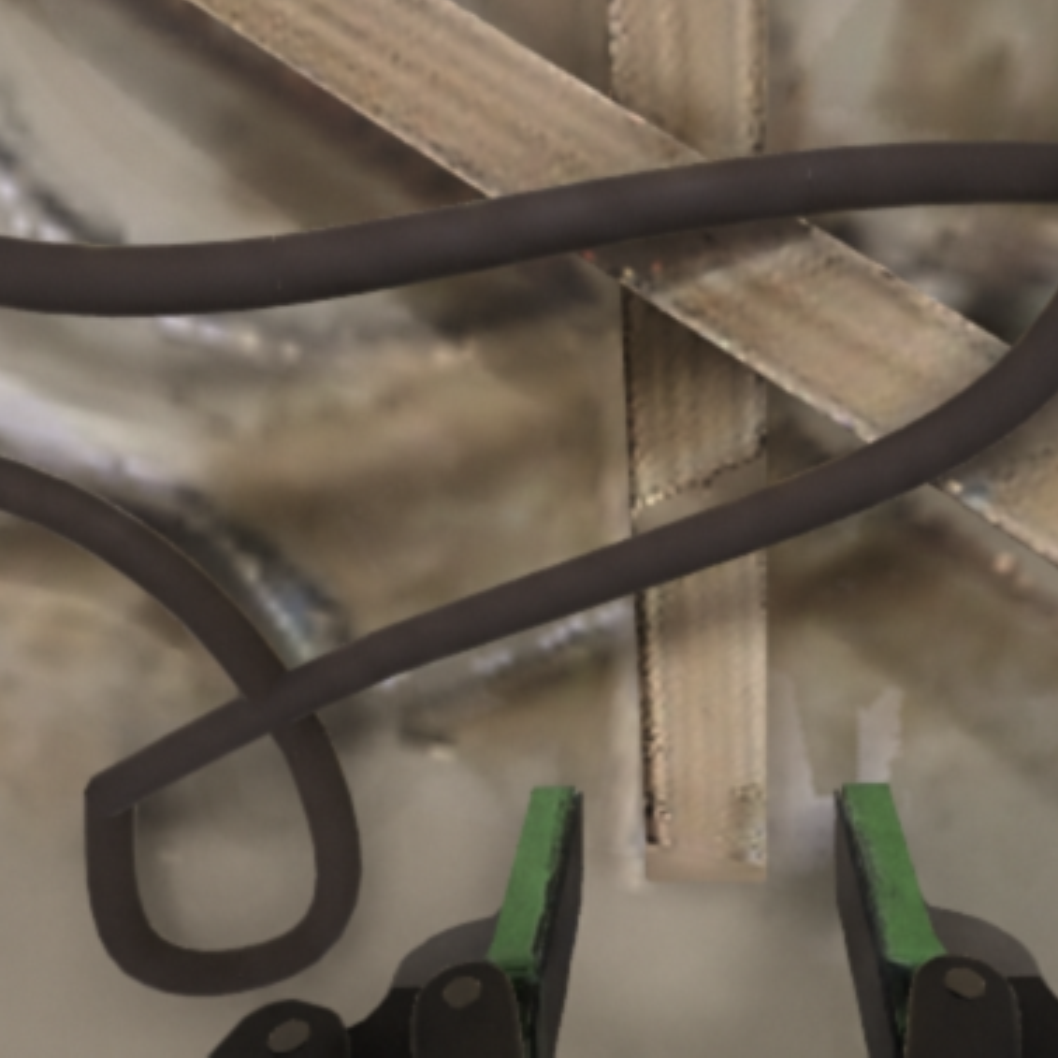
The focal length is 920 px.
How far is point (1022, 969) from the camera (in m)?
0.11
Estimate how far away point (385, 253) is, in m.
0.10
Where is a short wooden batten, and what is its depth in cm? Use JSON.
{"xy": [702, 747], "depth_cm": 15.8}
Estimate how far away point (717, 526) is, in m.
0.11
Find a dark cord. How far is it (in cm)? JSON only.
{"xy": [124, 284], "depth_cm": 9.5}
